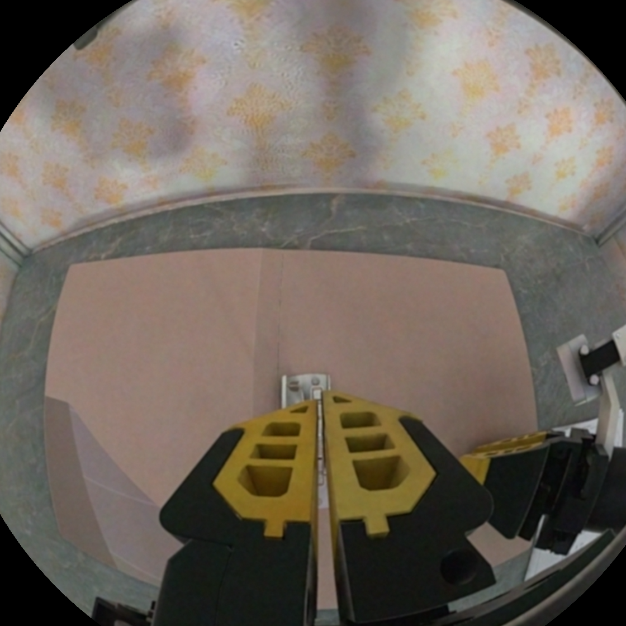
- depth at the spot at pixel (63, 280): 0.223 metres
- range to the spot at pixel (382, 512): 0.030 metres
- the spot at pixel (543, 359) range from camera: 0.193 metres
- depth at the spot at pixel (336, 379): 0.179 metres
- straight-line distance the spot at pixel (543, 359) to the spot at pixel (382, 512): 0.284 metres
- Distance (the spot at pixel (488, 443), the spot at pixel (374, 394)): 0.114 metres
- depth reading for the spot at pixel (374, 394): 0.177 metres
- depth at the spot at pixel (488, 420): 0.169 metres
